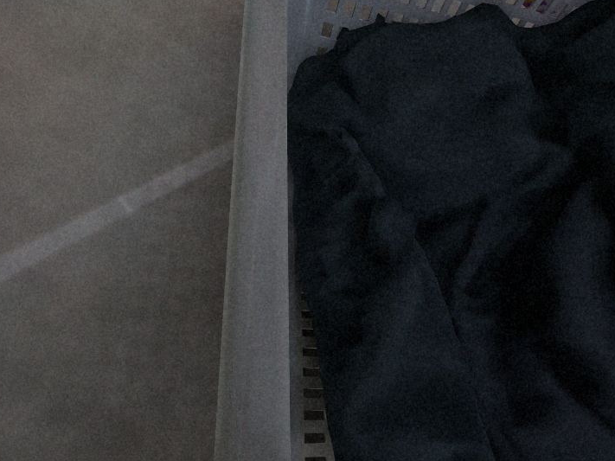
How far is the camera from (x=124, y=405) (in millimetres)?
158

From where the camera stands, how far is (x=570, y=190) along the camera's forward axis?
0.220 meters

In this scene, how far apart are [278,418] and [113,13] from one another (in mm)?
260

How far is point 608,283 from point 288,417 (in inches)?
7.11

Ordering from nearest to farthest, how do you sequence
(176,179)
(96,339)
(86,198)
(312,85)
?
(96,339), (86,198), (176,179), (312,85)

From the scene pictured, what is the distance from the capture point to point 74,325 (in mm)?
162

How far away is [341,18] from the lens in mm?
235

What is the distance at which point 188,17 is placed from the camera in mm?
249

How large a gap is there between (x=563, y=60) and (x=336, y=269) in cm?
19.8

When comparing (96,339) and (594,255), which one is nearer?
(96,339)

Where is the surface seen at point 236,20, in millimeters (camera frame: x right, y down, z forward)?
(-50, -142, 263)

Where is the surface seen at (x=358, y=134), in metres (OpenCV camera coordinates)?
(0.027, -0.054, 0.222)

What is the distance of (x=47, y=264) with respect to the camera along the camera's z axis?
167 mm

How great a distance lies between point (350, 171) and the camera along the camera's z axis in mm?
174

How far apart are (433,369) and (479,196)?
0.128 m

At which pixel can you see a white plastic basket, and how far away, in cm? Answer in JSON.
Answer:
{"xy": [253, 412], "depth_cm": 6.4}

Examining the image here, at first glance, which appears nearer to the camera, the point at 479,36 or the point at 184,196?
the point at 184,196

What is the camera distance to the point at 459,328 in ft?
0.644
